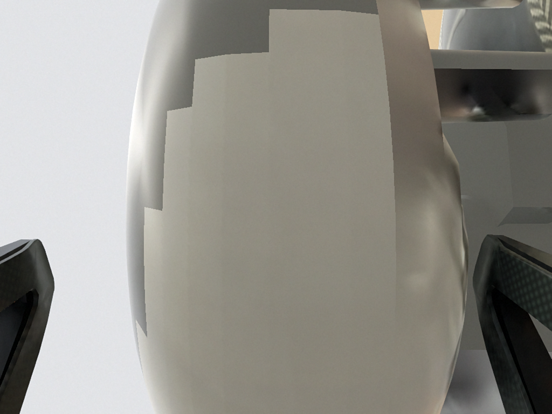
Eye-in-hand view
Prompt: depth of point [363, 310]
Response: 8.8 centimetres

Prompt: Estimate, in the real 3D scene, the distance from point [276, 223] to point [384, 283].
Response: 2.3 centimetres

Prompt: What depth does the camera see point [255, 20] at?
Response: 10.0 centimetres

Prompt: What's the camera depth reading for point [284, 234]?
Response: 8.7 centimetres

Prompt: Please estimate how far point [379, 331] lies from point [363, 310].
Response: 0.5 centimetres

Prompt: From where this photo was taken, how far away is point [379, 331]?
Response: 8.9 centimetres

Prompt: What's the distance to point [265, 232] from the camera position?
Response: 8.7 centimetres

